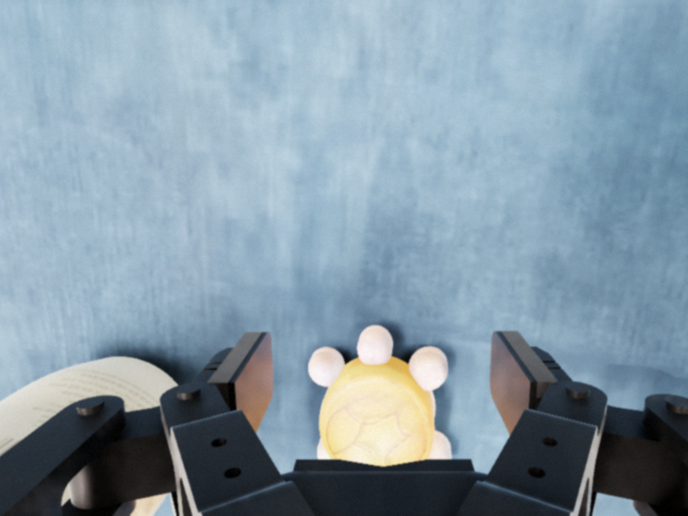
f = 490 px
What is the depth value of point <18, 339> in inches?
9.0

So how far away from us is point <144, 344> in this picture in inches?
8.6

Verify: point <466, 306> has smaller depth from the camera than point <270, 448>. (Y/N)
Y

Which would the camera see as farther away: point <356, 358> or point <685, 513>?
point <356, 358>

